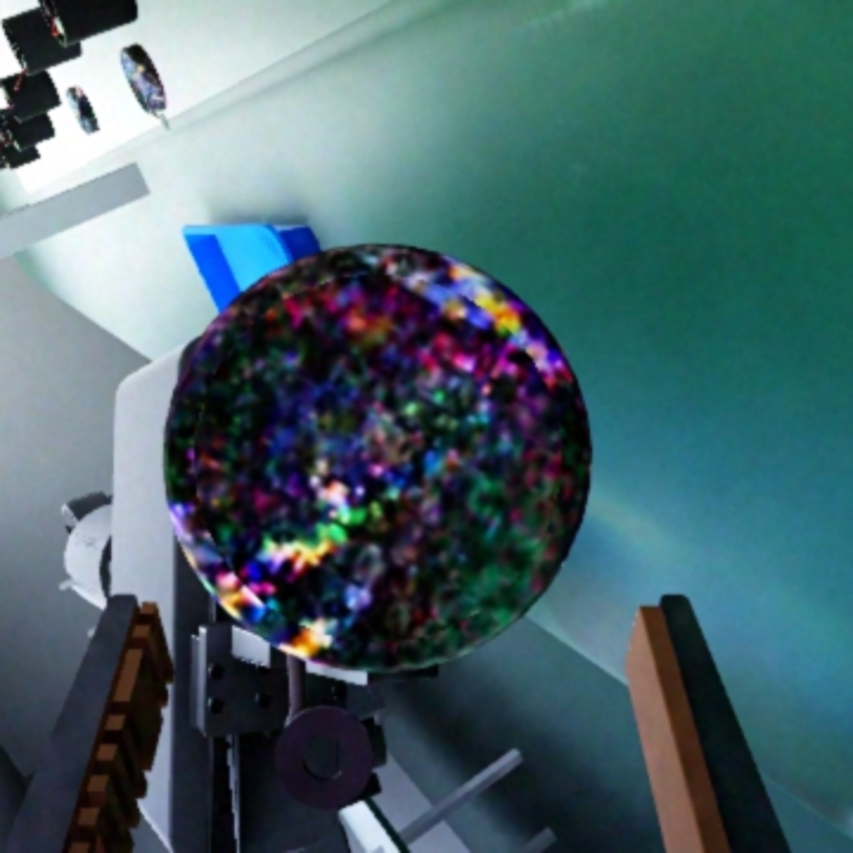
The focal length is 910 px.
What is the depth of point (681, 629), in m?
0.123
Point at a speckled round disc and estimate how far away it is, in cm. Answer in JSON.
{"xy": [316, 418], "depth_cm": 15.5}
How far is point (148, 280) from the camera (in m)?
1.825
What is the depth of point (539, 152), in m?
0.466
